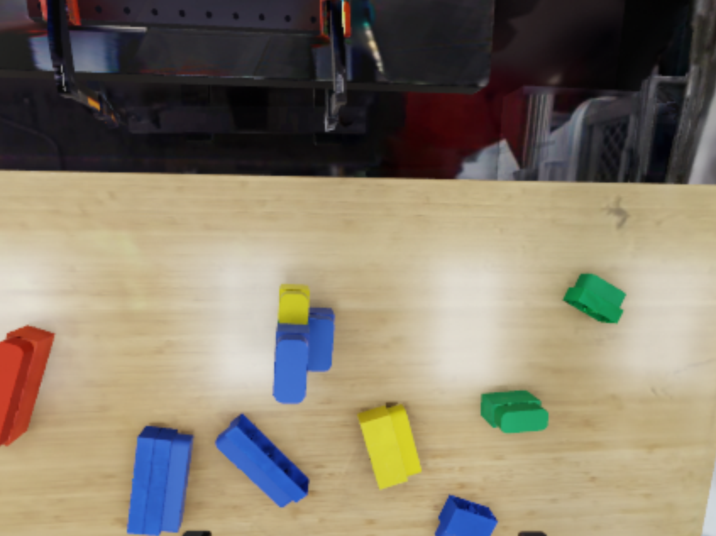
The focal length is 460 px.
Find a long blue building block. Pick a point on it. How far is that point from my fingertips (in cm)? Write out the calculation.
Where the fingertips would meet: pixel (364, 529), depth ≈ 14.3 cm
Long blue building block: pixel (285, 481), depth ≈ 56.2 cm
Forward = object depth - fingertip depth = 56.2 - 14.3 = 41.9 cm
Right of the fingertips ≈ -8.2 cm
Down from the fingertips ≈ 13.8 cm
Total distance = √(forward² + right² + down²) = √(41.9² + (-8.2)² + 13.8²) = 44.9 cm
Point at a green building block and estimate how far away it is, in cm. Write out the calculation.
Position in the image: (606, 300)
Opposite edges: (575, 285), (622, 312)
Span in the image = √((622 - 575)² + (312 - 285)²) = 54 px
Actual span ≈ 6.5 cm
Depth = focal length · actual span / span in the image = 460 · 6.5 / 54 = 55.4 cm
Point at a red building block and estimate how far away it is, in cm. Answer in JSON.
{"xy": [11, 391], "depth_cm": 47.8}
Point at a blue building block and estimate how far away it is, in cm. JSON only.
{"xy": [187, 447], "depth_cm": 54.3}
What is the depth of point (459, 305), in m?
0.579
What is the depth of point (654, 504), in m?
0.676
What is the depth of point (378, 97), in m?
1.255
